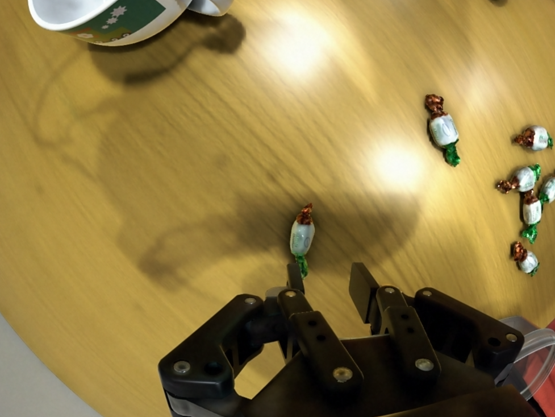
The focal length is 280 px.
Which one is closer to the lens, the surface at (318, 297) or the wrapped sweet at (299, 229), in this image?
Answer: wrapped sweet at (299, 229)
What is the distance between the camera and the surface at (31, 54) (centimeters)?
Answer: 18.9
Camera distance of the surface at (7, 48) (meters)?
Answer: 0.186
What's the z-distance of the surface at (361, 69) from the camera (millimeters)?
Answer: 185
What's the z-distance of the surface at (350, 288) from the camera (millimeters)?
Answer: 167
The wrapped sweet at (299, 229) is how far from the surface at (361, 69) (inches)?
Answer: 5.0
